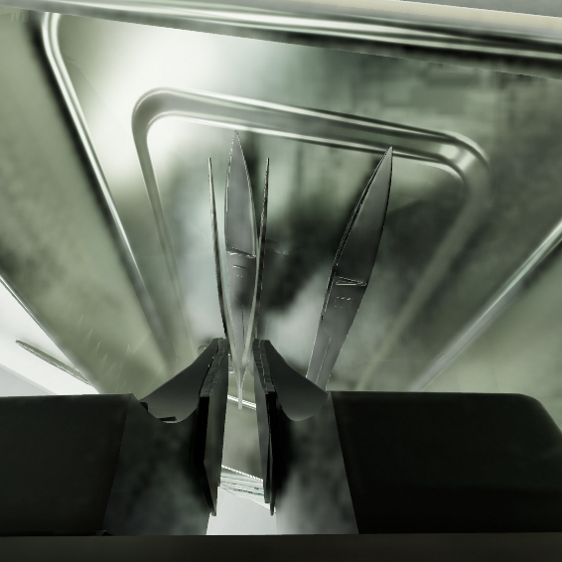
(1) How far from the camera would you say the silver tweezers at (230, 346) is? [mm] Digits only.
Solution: 130
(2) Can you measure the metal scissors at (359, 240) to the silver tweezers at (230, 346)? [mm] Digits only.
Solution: 59
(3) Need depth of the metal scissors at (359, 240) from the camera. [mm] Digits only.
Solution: 104
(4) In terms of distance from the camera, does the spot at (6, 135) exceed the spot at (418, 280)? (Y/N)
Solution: N
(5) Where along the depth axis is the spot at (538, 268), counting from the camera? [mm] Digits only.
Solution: 102
